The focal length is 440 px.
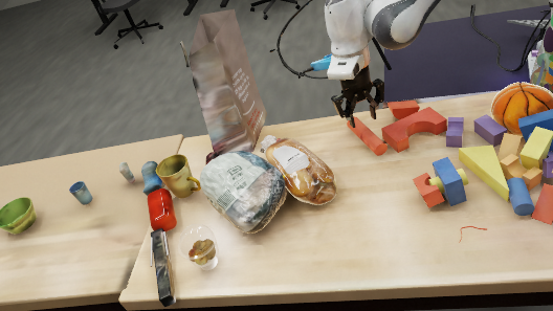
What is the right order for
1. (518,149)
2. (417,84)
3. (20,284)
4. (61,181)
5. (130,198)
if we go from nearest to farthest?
(518,149), (20,284), (130,198), (61,181), (417,84)

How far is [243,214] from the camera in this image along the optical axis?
100.0cm

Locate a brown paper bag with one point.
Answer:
(231, 91)

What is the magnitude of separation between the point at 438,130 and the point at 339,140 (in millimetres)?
261

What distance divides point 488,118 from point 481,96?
6.21 inches

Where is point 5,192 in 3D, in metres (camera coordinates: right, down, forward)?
(-0.916, 0.124, 1.479)

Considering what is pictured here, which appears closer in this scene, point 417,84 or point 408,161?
point 408,161

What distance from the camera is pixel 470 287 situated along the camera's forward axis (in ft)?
2.755

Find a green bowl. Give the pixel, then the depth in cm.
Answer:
[21,213], 134.4 cm

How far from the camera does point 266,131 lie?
136.4cm

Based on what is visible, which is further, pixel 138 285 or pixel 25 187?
pixel 25 187

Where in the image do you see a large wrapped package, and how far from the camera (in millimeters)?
(222,183), 1066 millimeters

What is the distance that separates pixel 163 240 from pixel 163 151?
422mm

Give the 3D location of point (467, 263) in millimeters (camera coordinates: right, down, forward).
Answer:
(372, 210, 866)

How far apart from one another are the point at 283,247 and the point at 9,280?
0.739m

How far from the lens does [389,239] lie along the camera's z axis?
0.953 metres

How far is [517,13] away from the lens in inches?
68.26

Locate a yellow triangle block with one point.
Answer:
[488,167]

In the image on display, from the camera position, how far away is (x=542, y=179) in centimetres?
97.0

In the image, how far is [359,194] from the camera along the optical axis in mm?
1071

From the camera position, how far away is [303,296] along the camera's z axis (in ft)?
3.013
